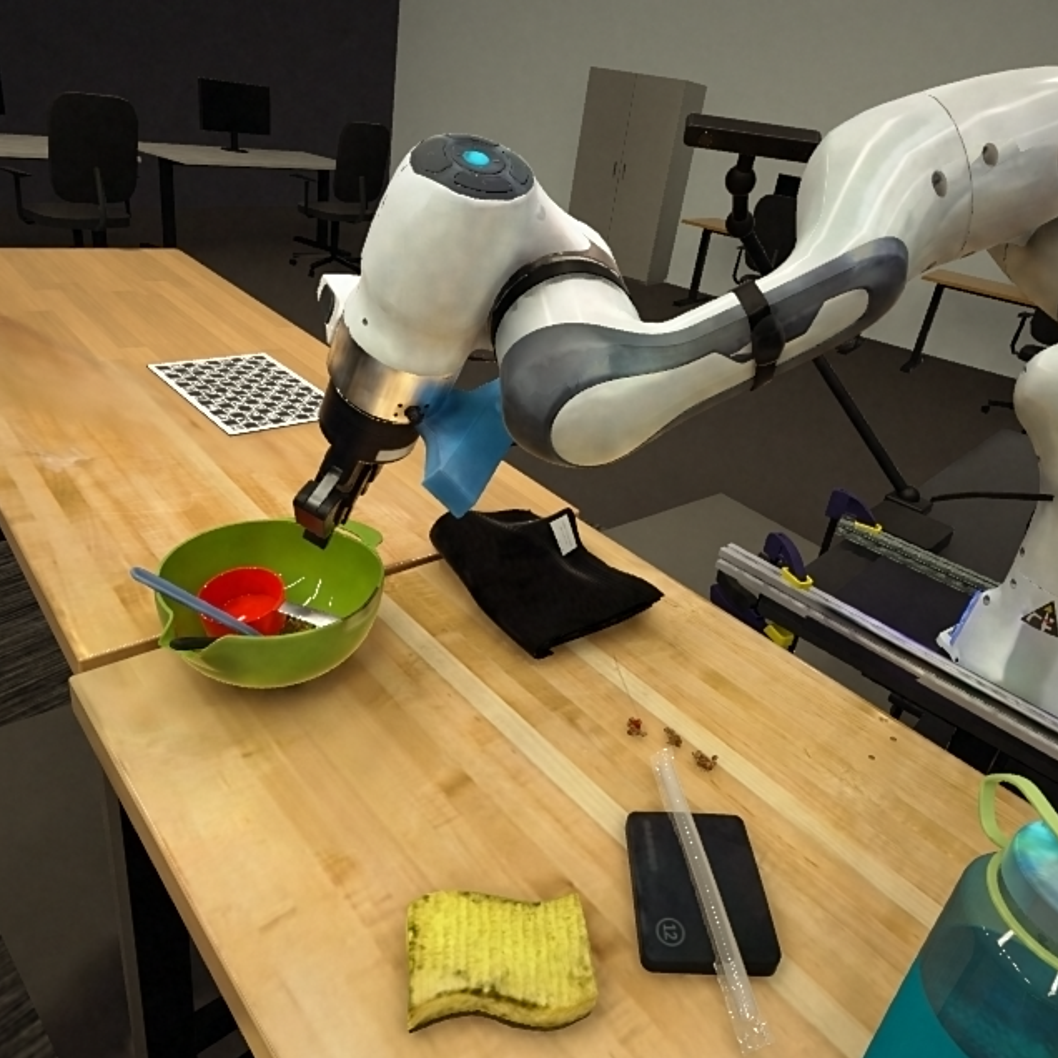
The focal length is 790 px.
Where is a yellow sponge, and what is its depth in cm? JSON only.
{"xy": [474, 950], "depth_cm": 47.9}
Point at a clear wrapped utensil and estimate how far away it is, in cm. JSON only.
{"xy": [754, 1027], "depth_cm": 46.9}
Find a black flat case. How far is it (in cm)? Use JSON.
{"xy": [674, 907], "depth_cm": 54.0}
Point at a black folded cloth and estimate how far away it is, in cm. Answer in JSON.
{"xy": [543, 581], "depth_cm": 81.5}
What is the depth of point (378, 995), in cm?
47.4
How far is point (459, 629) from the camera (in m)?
0.806
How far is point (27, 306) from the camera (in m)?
1.452
